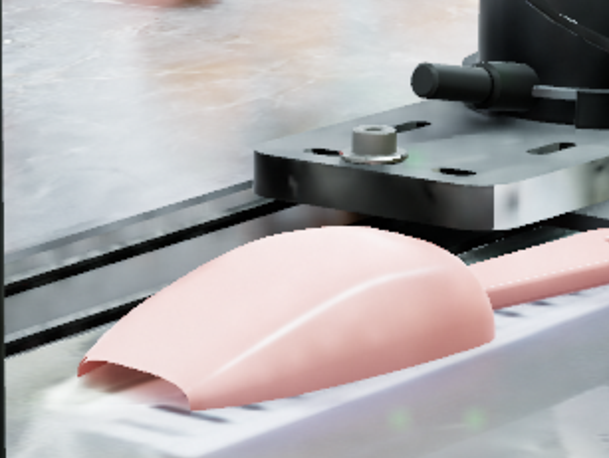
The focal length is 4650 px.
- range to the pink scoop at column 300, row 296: 91.4 cm
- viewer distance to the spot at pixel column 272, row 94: 118.8 cm
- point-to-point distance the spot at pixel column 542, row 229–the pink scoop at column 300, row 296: 13.4 cm
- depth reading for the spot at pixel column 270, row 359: 90.2 cm
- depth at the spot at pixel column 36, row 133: 114.4 cm
